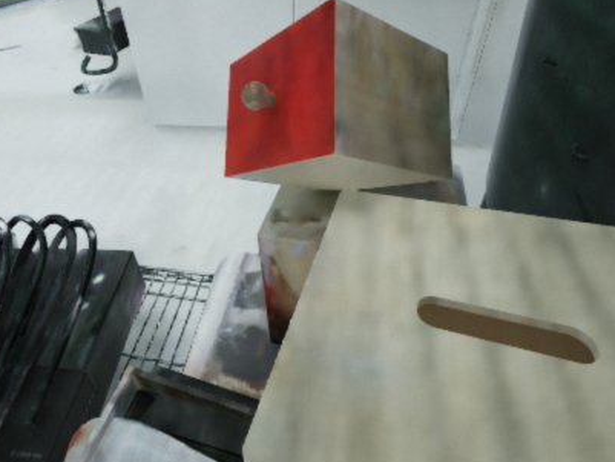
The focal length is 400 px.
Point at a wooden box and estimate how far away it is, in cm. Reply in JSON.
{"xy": [382, 114], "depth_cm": 23.9}
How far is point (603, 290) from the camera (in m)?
0.161
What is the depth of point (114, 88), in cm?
153.0
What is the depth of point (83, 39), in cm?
137.9
